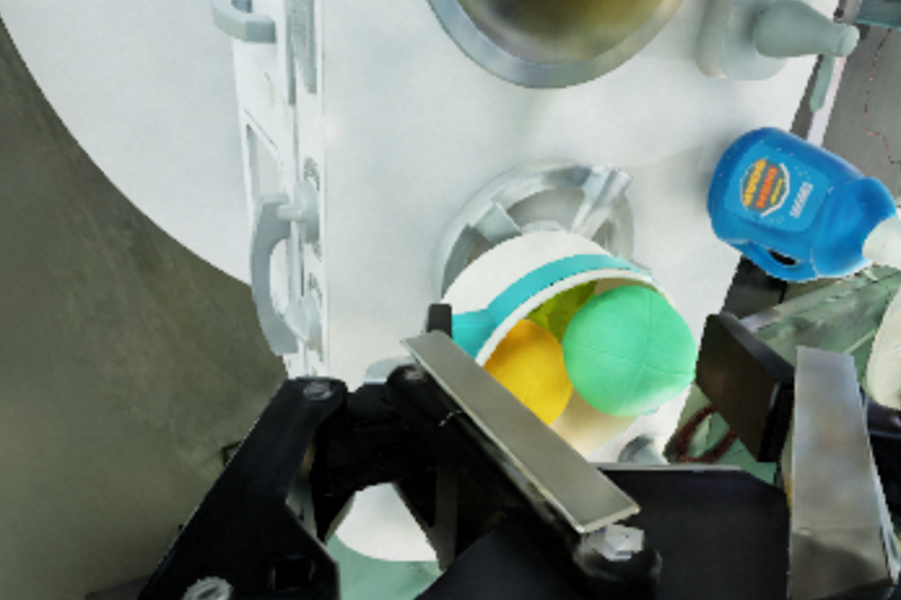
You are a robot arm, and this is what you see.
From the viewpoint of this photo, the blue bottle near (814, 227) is 327 millimeters away.
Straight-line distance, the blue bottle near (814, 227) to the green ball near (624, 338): 146 millimeters.
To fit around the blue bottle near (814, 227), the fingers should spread 97 millimeters.
